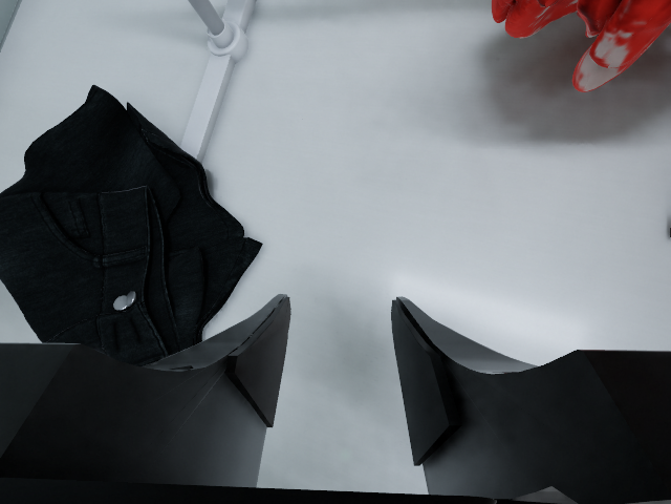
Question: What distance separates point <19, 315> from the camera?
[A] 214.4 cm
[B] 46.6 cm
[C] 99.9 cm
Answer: B

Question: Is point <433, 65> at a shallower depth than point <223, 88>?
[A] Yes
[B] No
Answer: A

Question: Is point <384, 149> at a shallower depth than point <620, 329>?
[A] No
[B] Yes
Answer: A

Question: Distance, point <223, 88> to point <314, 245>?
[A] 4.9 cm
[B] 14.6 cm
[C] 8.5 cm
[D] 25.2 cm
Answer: D

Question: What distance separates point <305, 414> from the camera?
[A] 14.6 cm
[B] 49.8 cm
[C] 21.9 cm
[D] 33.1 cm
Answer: D

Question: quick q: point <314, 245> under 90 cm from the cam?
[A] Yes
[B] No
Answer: A

